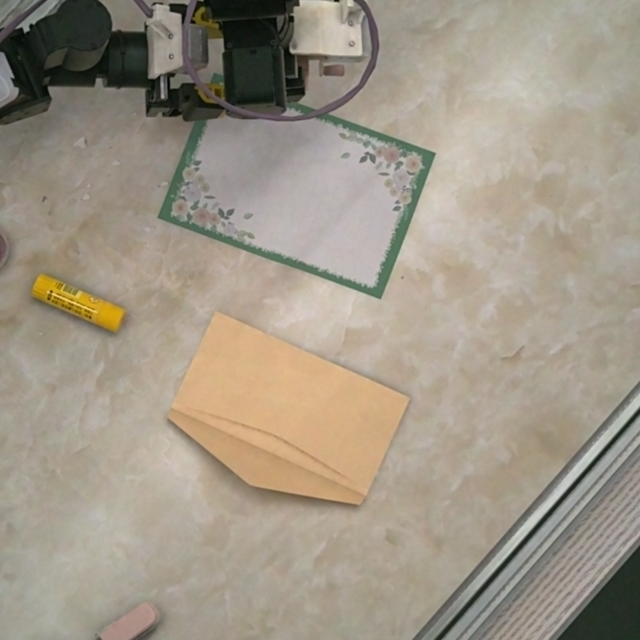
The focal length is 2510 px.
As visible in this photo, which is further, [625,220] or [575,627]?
[575,627]

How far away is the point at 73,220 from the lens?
8.546ft

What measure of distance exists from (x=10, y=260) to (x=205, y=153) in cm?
23.1

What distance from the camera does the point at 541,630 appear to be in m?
1.758

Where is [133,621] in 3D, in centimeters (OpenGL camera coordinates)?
(-18.7, -30.1, -250.1)

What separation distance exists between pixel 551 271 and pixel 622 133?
6.52 inches

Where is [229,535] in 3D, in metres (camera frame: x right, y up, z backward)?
(-0.093, -0.220, -2.554)

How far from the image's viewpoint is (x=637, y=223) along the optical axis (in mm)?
2608

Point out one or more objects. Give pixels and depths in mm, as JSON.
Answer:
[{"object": "white letter", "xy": [233, 191], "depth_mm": 2610}, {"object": "yellow glue stick", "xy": [90, 305], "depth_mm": 2565}, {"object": "tan envelope", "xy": [299, 440], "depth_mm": 2565}, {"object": "yellow cylinder", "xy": [114, 319], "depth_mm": 2563}, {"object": "pink stapler", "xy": [128, 633], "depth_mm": 2502}]

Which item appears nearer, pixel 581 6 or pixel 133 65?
pixel 133 65

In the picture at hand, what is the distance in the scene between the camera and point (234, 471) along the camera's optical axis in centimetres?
253.1

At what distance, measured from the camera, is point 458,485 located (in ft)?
8.412

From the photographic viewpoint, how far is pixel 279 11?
7.320 ft

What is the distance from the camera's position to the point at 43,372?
257.9 centimetres

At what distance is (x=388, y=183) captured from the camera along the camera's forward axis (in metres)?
2.612

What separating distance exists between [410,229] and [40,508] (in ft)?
1.566

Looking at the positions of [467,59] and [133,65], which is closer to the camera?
[133,65]

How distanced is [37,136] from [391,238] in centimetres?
38.4
